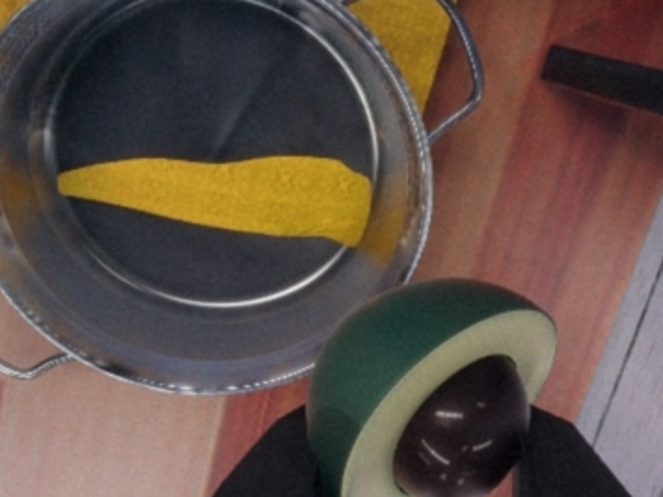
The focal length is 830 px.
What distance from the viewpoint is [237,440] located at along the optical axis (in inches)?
9.61

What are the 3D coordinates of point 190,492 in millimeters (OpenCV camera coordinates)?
(-41, 72, 248)

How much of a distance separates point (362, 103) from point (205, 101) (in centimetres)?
3.8

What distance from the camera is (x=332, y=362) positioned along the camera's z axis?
0.465ft

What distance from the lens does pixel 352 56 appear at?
200 millimetres

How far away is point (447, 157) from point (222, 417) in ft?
0.322

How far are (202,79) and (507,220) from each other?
89 mm

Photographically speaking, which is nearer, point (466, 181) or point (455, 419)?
point (455, 419)

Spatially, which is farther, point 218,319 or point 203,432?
point 203,432

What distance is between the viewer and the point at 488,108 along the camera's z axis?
0.717 ft

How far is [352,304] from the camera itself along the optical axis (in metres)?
0.202

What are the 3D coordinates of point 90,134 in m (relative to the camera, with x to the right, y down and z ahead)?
(-0.057, -0.027, 0.207)

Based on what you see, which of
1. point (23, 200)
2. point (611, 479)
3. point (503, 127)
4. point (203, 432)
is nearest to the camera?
point (611, 479)

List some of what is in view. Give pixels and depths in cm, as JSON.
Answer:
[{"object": "avocado", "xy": [375, 397], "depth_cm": 13.1}, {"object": "silver metal pot", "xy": [135, 41], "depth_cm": 20.0}]

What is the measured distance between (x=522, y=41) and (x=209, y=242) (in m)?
0.096

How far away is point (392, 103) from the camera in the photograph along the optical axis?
18.3 centimetres

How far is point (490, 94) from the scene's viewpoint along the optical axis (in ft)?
0.713

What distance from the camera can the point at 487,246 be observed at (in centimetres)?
23.1
